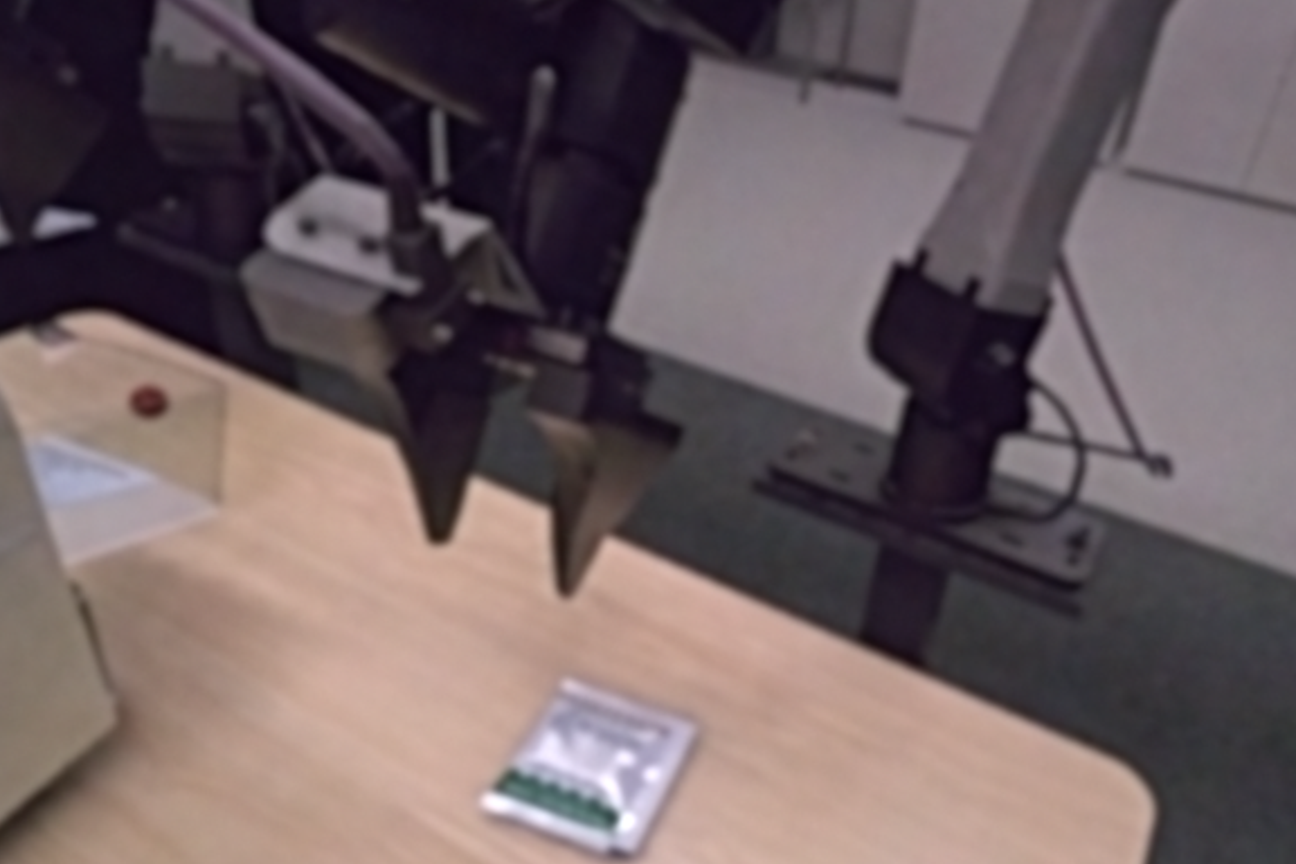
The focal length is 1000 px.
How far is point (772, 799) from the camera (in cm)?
44.2
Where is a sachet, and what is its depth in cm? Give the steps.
Pixel: (586, 745)
Endpoints: (526, 741), (663, 793)
Size in pixels = sqrt((663 - 526)^2 + (793 - 741)^2) = 147 px
Physical size ≈ 6.5 cm
Distance = focal length * physical size / size in pixels = 1000 * 6.5 / 147 = 44.2 cm
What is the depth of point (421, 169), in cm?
198.2
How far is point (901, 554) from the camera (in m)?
0.62
